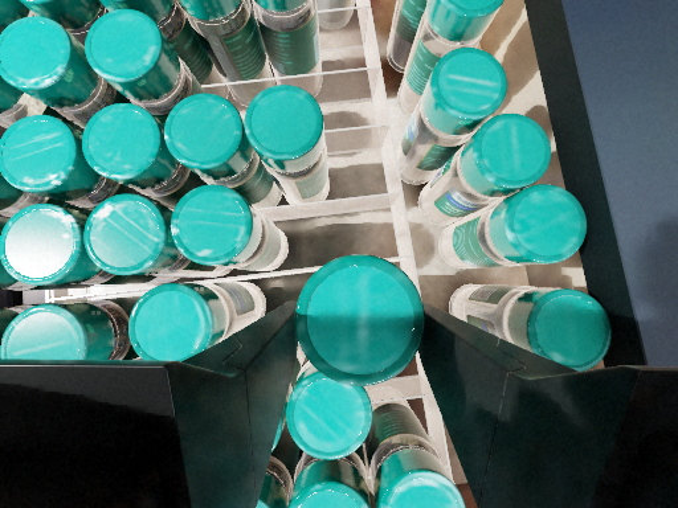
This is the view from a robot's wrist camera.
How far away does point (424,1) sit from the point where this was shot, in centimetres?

21.0 cm

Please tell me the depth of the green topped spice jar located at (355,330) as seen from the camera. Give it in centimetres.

9.5 cm

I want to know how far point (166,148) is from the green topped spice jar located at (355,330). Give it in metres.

0.143 m

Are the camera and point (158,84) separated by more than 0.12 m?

Yes

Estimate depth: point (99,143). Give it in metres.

0.157 m

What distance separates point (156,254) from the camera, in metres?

0.150 m

